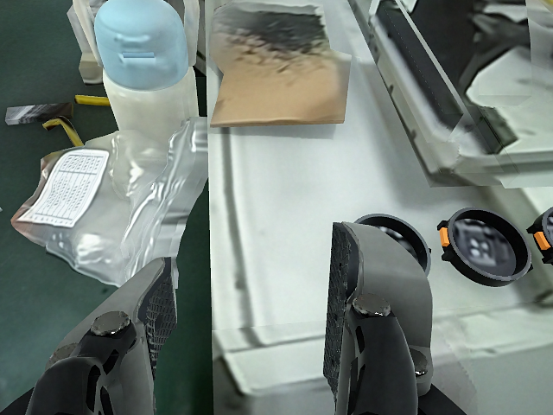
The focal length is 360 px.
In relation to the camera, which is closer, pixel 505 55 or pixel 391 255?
pixel 391 255

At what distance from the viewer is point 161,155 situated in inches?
13.46

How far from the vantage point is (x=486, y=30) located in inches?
8.15

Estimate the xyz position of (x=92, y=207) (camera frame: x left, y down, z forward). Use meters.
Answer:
(0.160, 0.000, 0.316)

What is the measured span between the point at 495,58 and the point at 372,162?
0.295 feet

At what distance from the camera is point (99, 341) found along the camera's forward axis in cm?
7.4

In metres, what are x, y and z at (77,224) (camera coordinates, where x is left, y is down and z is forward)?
(0.166, 0.014, 0.305)

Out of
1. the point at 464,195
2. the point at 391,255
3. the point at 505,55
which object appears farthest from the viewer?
the point at 464,195

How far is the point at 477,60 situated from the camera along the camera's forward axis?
8.12 inches

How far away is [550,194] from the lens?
0.249 metres

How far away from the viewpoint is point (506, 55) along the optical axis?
0.209 metres

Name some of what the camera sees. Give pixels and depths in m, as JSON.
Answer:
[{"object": "labelled plastic bag", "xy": [124, 194], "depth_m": 0.325}, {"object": "stained cardboard scrap", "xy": [279, 66], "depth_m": 0.284}, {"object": "watch housing", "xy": [466, 233], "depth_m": 0.218}, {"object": "blue capped flask", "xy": [178, 98], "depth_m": 0.316}]

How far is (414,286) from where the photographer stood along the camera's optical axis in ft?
0.280

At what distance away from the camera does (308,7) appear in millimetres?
339

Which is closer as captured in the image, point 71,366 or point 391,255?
point 71,366

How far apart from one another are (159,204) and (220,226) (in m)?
0.104

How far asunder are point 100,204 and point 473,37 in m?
0.304

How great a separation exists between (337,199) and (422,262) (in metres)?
0.061
